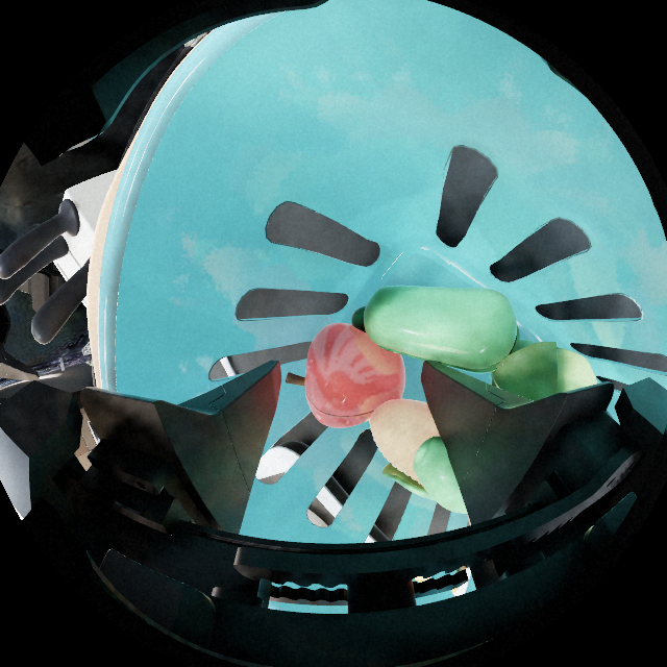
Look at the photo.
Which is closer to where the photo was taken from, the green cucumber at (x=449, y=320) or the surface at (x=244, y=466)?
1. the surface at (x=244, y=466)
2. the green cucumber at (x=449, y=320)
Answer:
1. the surface at (x=244, y=466)
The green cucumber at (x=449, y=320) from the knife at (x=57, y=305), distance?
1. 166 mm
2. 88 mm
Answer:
1. 166 mm
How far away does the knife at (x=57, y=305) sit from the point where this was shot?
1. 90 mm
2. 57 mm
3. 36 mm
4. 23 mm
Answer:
2. 57 mm
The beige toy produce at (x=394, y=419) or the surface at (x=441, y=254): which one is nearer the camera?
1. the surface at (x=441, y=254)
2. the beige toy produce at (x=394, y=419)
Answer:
2. the beige toy produce at (x=394, y=419)
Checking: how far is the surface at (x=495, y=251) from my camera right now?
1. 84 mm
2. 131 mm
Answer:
1. 84 mm
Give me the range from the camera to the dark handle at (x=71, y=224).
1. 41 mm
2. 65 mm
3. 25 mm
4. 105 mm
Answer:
2. 65 mm
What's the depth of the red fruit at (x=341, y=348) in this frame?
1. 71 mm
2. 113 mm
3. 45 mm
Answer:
2. 113 mm
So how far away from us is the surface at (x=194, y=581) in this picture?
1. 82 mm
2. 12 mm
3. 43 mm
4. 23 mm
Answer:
4. 23 mm
